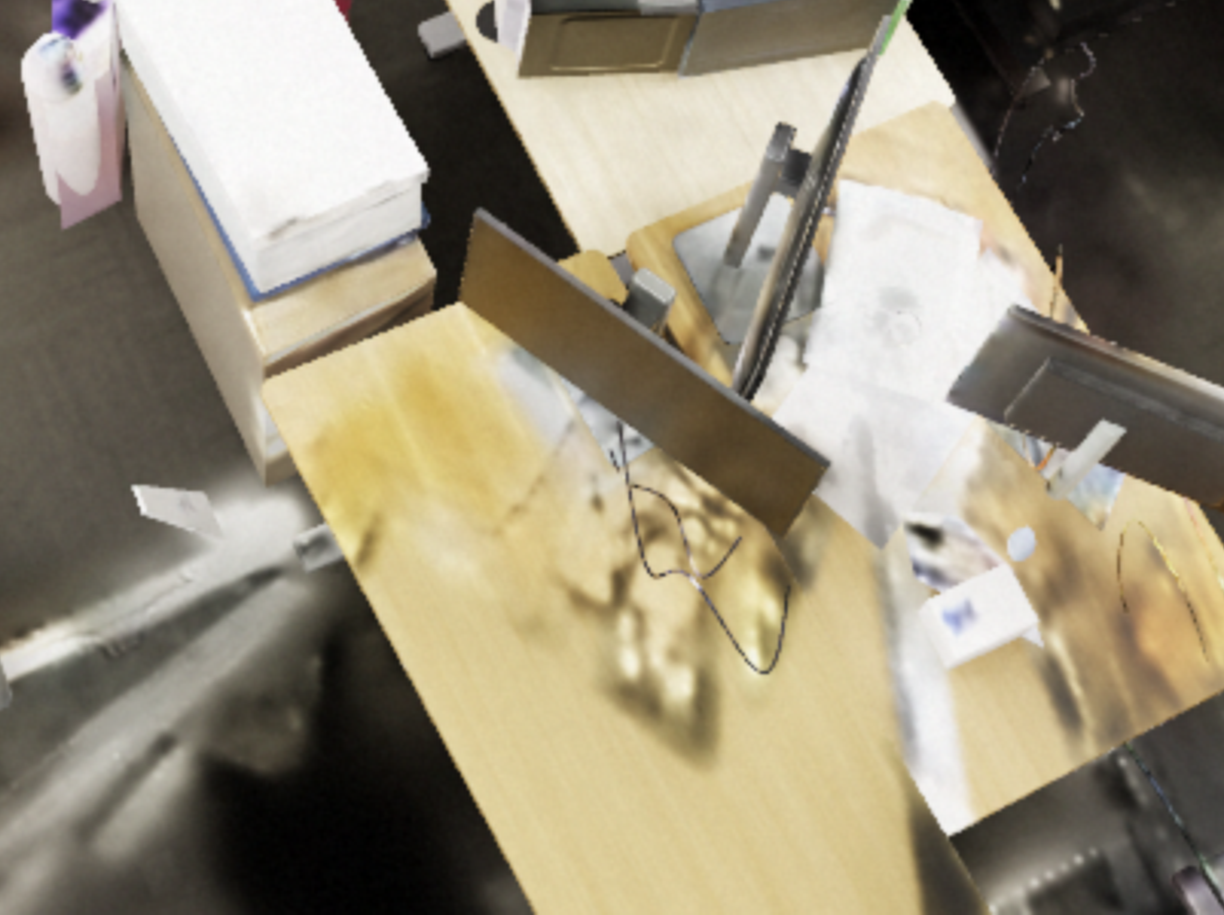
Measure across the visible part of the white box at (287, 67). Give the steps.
True size ≈ 29.9 cm
Edge pixels: (183, 126), (350, 32)
Apparent size = √((350 − 183)² + (126 − 32)²) = 192 px
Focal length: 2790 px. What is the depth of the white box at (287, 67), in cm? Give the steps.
Distance from the camera = focal length × true size ÷ apparent size = 2790 × 29.9 ÷ 192 = 434.5 cm
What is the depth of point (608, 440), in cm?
429.8
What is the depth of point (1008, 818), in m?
4.84
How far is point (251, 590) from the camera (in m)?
4.98
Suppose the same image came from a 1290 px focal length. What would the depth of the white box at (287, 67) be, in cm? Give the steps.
Distance from the camera = focal length × true size ÷ apparent size = 1290 × 29.9 ÷ 192 = 200.9 cm
